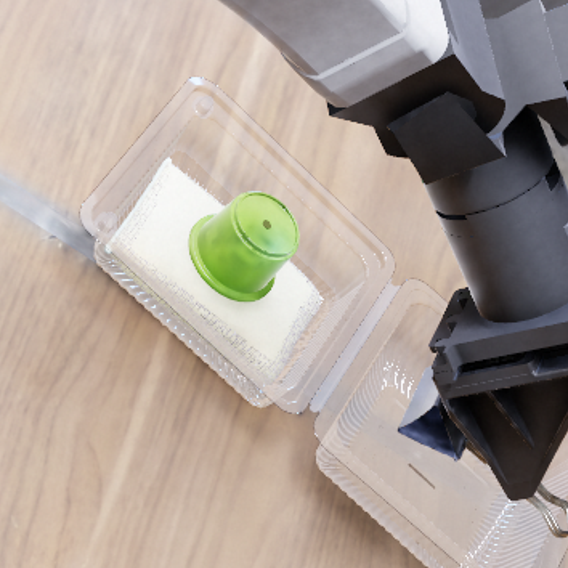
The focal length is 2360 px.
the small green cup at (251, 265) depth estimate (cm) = 115.4
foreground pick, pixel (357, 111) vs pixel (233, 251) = pixel (357, 111)
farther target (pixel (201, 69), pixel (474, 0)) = pixel (201, 69)
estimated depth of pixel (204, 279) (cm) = 116.4
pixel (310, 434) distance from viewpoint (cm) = 118.7
